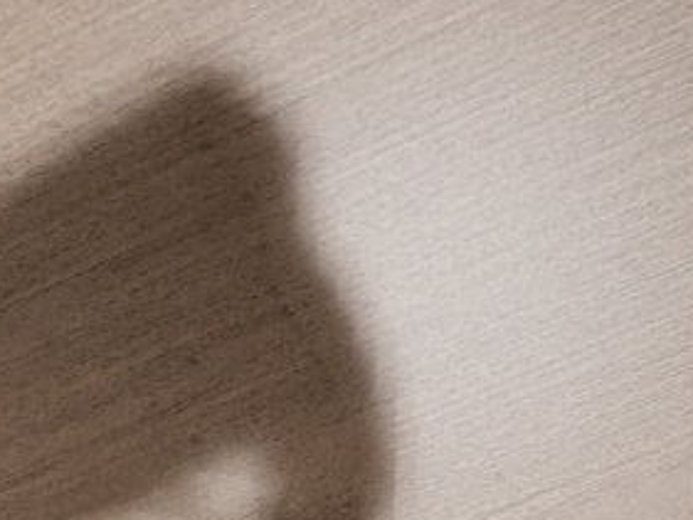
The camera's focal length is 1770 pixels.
Tell me how far into the scene pixel (218, 319) sits, measured from the camera.
[A] 640 mm
[B] 411 mm
-> [B]
Report the depth value at pixel (679, 205).
[A] 1846 mm
[B] 382 mm
[C] 840 mm
[D] 4056 mm
-> [B]
Let me know whether pixel (149, 462) is farther from the camera than 200 mm.
[A] Yes
[B] No
-> [A]
how far pixel (435, 139) from pixel (129, 491)
[A] 76 mm
[B] 117 mm
-> [B]
How far are pixel (149, 462) and pixel (420, 454) from each other?
[A] 66 mm
[B] 109 mm
-> [A]
How far from the camera would you say pixel (420, 454) is?
[A] 665 mm
[B] 413 mm
-> [B]
